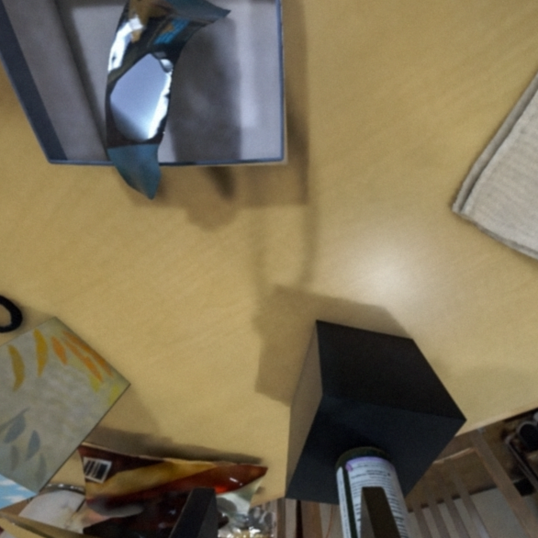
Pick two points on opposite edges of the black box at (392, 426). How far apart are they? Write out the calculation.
Real size ~ 16.6 cm
Edge pixels: (291, 406), (451, 438)
Size in pixels = sqrt((451 - 291)**2 + (438 - 406)**2) = 163 px
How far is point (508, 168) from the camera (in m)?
0.201
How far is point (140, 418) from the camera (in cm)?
35.9
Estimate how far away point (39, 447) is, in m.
0.227
